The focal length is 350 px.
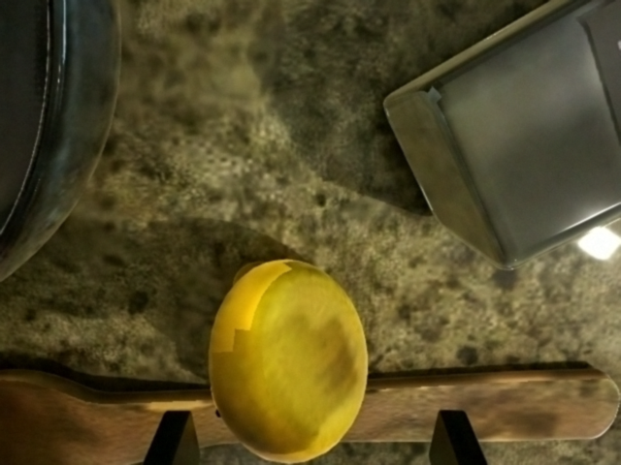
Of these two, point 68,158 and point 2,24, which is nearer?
point 68,158

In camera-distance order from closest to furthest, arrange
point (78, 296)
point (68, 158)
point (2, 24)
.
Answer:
1. point (68, 158)
2. point (2, 24)
3. point (78, 296)

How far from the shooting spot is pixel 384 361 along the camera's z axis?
16.2 cm

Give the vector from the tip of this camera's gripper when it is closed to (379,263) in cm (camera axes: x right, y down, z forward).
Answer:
(2.8, -4.3, 3.7)

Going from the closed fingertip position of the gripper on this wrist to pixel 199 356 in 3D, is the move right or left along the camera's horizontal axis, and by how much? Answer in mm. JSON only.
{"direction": "left", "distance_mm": 52}

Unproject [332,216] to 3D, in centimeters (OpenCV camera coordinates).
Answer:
(0.9, -0.6, 14.2)

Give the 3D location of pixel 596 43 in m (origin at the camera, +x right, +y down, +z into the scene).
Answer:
(0.060, -0.040, 0.075)

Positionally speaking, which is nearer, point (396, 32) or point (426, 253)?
point (396, 32)

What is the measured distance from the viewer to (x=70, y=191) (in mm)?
87

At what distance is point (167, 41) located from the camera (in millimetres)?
124

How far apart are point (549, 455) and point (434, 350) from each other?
0.296ft

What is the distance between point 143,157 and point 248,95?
47 mm

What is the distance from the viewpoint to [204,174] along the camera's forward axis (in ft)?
0.449

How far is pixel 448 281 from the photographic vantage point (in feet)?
0.496

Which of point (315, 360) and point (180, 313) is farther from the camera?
point (180, 313)

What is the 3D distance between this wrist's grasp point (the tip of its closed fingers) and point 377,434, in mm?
71

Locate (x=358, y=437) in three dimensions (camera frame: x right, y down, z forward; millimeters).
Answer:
(22, 95, 164)

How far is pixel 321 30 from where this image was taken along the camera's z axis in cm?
12.3

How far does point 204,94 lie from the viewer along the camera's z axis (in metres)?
0.129

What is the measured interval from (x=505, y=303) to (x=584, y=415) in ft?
0.217

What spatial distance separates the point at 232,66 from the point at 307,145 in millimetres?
38

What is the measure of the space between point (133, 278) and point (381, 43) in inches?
5.28

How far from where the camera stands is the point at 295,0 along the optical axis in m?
0.121

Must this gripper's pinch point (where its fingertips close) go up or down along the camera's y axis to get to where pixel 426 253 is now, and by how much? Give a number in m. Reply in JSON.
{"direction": "up", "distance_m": 0.048}

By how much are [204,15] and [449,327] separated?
0.157m

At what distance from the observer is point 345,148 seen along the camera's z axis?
0.135m

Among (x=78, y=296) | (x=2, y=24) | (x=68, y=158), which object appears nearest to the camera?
(x=68, y=158)
